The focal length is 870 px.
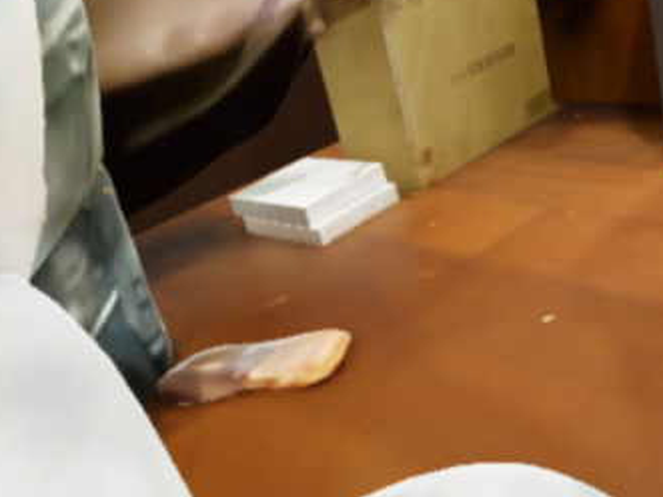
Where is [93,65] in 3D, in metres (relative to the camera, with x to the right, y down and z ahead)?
(-0.172, -0.133, 0.641)

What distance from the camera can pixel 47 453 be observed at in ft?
1.155

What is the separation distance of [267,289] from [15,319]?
1.594ft

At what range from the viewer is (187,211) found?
1178 mm

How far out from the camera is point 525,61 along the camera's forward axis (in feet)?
3.579

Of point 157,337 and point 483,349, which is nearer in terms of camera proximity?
point 483,349

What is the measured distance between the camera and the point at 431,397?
619 millimetres

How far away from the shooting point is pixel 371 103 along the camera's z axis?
3.270 ft

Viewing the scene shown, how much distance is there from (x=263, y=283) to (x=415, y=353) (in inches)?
9.97

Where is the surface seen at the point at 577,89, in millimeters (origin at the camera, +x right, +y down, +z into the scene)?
(330, -214, 1138)

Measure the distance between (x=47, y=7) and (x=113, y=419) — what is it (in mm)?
315

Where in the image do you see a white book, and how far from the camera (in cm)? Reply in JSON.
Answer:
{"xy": [329, 187], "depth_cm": 96.5}

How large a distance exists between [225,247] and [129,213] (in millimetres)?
131

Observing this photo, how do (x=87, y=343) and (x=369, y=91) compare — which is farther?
(x=369, y=91)

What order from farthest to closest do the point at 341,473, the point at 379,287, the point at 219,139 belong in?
the point at 219,139, the point at 379,287, the point at 341,473

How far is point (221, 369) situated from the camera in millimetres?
703

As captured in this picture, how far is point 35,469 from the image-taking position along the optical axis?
1.139ft

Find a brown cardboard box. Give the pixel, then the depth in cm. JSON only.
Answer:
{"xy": [391, 81], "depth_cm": 95.5}

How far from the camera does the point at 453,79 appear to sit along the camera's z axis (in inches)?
39.73
